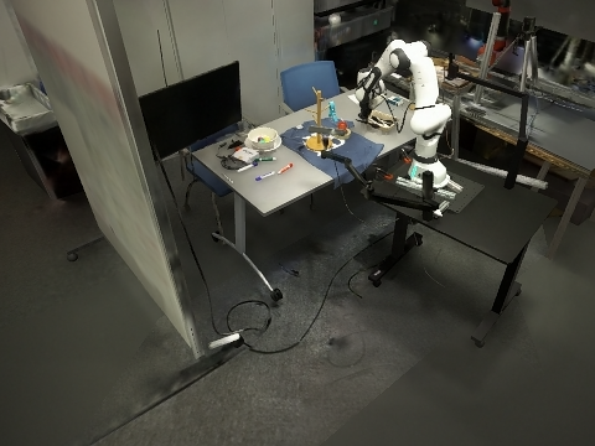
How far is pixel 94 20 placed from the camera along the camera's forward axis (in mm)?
1502

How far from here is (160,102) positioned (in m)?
2.40

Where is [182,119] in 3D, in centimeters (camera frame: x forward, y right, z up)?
(256.2, -60.4, 54.6)

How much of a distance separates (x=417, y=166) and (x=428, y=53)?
1.851 feet

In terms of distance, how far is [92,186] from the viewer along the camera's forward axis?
2804 millimetres

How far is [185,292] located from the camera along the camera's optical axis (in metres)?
2.25

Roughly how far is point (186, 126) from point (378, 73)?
3.470 ft

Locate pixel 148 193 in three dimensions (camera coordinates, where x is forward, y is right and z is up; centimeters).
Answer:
(186.3, -57.1, 11.2)

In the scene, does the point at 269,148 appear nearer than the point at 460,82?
Yes

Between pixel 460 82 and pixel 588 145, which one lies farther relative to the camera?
pixel 460 82

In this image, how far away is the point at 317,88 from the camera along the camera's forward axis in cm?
365.6

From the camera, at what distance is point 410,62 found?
2.29 metres

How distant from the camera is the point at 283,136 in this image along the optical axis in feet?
9.96

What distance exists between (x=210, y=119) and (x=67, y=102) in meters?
0.71

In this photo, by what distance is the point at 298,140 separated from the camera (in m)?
2.97

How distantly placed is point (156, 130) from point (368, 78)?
1140mm

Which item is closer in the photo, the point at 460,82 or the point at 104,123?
the point at 104,123

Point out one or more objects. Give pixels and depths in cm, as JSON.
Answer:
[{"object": "white bowl", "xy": [251, 135], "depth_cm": 296.8}]
